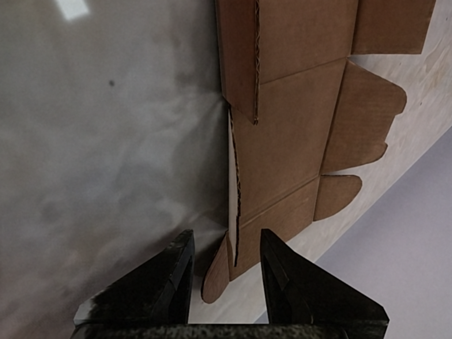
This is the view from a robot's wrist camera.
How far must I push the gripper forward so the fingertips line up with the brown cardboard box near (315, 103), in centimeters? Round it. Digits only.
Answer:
7
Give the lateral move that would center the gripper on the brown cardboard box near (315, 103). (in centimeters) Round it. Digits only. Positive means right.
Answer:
6
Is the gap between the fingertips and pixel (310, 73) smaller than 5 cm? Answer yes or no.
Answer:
no
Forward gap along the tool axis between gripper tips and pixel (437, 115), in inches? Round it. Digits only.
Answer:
11
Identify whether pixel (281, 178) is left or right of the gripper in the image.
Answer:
right
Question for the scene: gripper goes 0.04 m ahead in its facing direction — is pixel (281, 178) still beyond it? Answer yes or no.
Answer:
yes
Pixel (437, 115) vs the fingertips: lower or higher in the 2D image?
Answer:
higher
